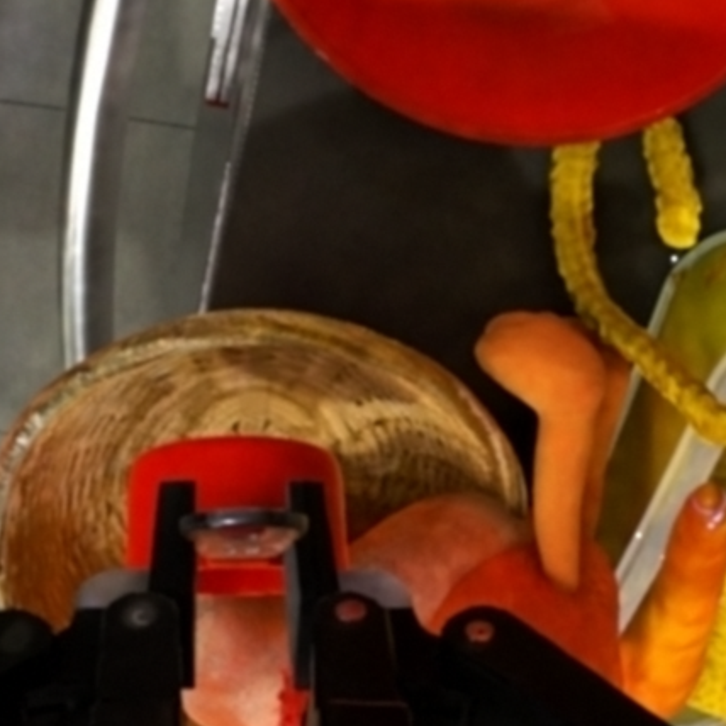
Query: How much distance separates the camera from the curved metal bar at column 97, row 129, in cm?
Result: 31.8 cm.
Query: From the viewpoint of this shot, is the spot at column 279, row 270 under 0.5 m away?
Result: Yes.
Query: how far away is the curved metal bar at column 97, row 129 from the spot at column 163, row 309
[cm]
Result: 100.4 cm.
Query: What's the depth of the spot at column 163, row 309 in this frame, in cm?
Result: 130.3 cm.
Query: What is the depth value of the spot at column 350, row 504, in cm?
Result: 33.1 cm.
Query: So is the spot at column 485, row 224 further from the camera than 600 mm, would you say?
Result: No.
